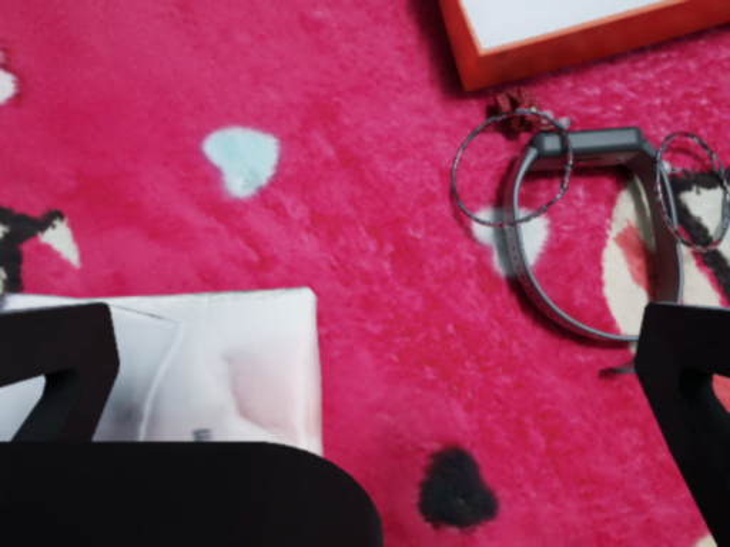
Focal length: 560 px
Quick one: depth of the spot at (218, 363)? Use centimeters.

Roughly 17.6cm

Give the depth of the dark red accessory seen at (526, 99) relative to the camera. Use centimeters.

Roughly 23.2cm

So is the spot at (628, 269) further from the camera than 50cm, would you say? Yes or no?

No

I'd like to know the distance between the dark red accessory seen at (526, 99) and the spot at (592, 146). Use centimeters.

Roughly 3.5cm

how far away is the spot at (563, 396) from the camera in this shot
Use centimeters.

Roughly 23.0cm

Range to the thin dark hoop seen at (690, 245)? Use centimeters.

Roughly 21.6cm

